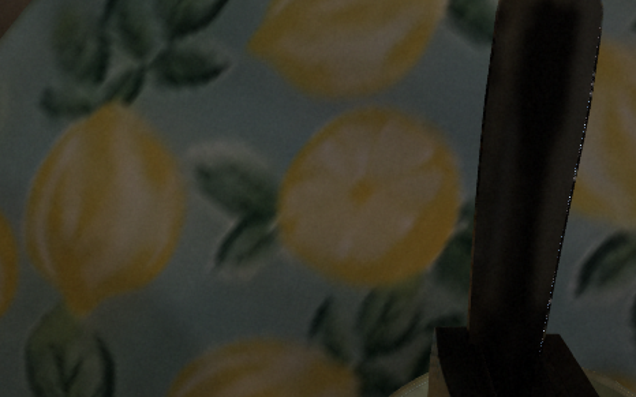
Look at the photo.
Depth of the surface at (306, 224) from the viewer?
1) 64 cm
2) 102 cm
3) 40 cm
4) 25 cm
=> 3
what is distance of the surface at (391, 367) to the camera
1) 18 cm
2) 4 cm
3) 8 cm
4) 39 cm
=> 4
Now find how far the surface at (318, 29) is from the surface at (391, 367).
1) 15 cm
2) 9 cm
=> 1
Measure the surface at (406, 75) to the surface at (101, 7), straight line.
1) 14 cm
2) 9 cm
=> 1
How far apart, point to point, are the surface at (376, 396) and the surface at (130, 18)?
1) 30 cm
2) 20 cm
=> 2
